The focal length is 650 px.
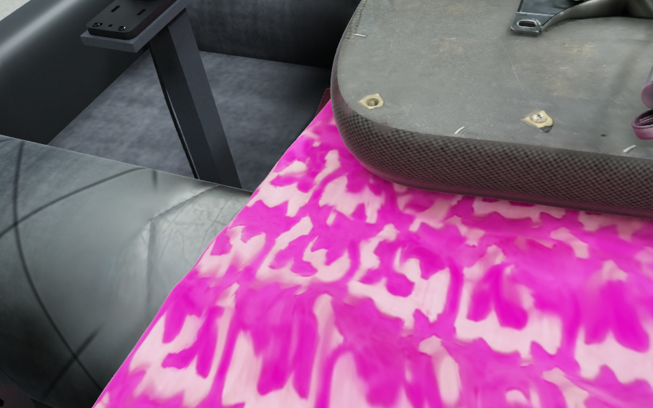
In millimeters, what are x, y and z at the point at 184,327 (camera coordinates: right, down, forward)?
(-99, 86, 453)

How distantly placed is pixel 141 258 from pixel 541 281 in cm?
31.5

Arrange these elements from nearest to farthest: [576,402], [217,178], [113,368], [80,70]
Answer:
1. [576,402]
2. [113,368]
3. [217,178]
4. [80,70]

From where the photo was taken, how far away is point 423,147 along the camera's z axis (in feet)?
1.516

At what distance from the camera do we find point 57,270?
0.564 metres

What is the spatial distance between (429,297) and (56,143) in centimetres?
107.9

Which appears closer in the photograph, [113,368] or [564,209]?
[564,209]

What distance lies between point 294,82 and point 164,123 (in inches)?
10.86

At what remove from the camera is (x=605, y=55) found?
50.5cm

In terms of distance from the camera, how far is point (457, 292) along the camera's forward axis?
438 mm

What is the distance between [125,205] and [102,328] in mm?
109

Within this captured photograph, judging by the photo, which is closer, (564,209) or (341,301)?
(341,301)

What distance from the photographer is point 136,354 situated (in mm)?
445

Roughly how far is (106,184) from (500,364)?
1.280 feet

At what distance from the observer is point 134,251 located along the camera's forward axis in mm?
546

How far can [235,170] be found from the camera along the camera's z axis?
1.046m

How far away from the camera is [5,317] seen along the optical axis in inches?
23.67

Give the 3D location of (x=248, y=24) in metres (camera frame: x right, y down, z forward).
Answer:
(-0.165, -0.380, 1.370)

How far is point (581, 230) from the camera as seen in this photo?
1.499ft

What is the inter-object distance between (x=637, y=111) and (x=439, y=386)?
0.235 meters

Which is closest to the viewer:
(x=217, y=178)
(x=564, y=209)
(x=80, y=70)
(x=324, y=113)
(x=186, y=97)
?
(x=564, y=209)

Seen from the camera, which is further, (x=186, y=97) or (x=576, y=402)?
(x=186, y=97)

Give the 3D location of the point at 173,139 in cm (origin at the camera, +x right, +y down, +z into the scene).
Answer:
(-29.8, -12.5, 126.1)
